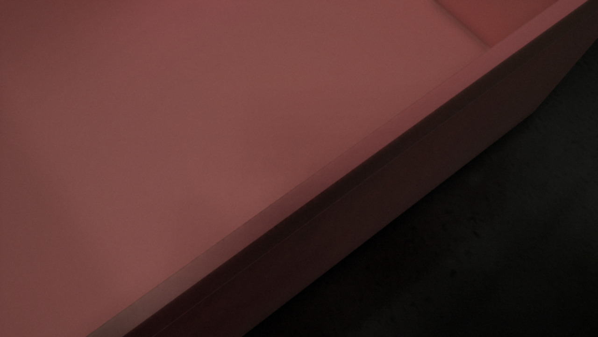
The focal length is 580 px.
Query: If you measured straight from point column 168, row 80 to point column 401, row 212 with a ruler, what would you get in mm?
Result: 111
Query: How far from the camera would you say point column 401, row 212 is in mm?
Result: 211
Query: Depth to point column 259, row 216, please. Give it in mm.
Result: 108
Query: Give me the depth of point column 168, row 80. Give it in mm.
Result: 243
